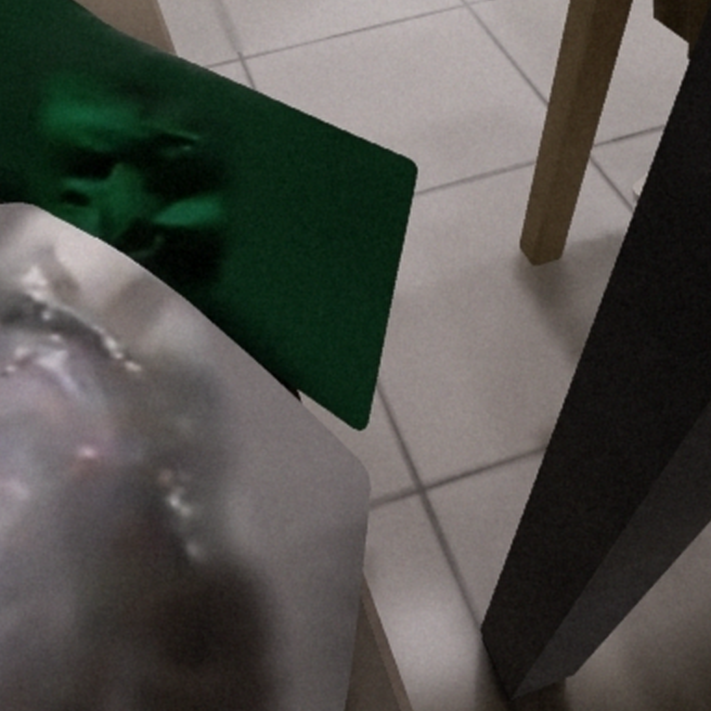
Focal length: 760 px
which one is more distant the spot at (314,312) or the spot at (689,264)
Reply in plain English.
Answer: It's the spot at (314,312).
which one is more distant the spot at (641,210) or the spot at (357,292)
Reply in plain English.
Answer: It's the spot at (357,292).
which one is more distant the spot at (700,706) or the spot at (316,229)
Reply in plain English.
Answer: It's the spot at (700,706).
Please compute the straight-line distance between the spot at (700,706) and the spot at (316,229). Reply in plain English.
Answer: Roughly 0.413 metres in a straight line.
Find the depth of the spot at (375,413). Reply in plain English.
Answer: The camera is 0.639 metres from the spot at (375,413).
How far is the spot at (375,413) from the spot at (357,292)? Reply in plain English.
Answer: It's about 0.344 metres.
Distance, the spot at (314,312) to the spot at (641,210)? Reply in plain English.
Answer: Straight line: 0.137 metres.
